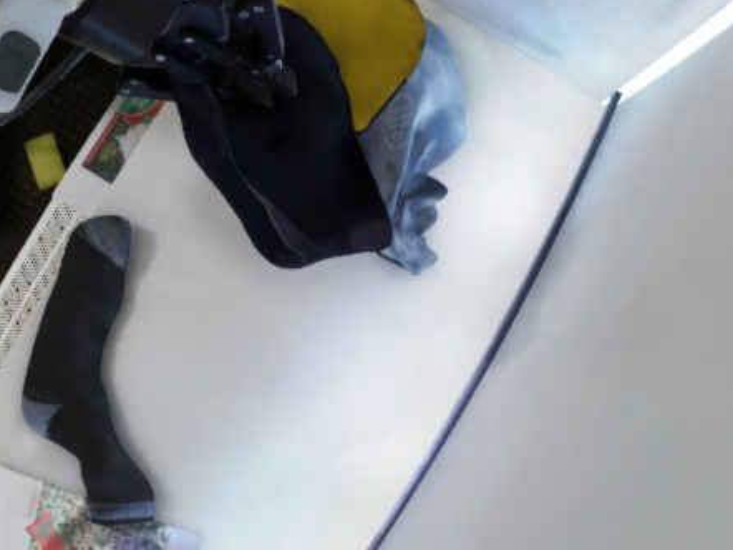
Query: what is the distance from camera to the surface at column 499, row 212 minus the distance to the surface at column 130, row 10
Report lengths in mm. Reply in plain English.
Result: It's 382 millimetres deeper.
Query: how far away is the surface at column 506, row 33 from the camera in this shot
Report lengths in mm. Reply in plain English.
Result: Around 711 millimetres.
Query: Estimate the real-world distance between the surface at column 506, row 33 and the surface at column 259, row 371. Report lengths in mm. Reply in plain English.
Result: Estimated: 435 millimetres.
Query: Judging from the image, how far is the dark sock at pixel column 58, row 400 from the surface at column 499, row 212 (mm)? Reply in plain English.
Result: Roughly 475 millimetres.
Query: What's the distance from my viewpoint to the surface at column 181, row 171 (mm)? Reply in plain English.
Result: It's about 669 millimetres away.
Query: Distance from camera to the dark sock at pixel column 58, row 400: does it exceed 800 millimetres? (yes/no)
Result: No
Query: How much distance separates the camera from the surface at column 12, row 381 (mm)? Reply in plain English.
Result: Estimated at 627 millimetres.
Query: Is the surface at column 259, row 371 nearer than 1000 millimetres to the camera or not? (yes/no)
Result: Yes
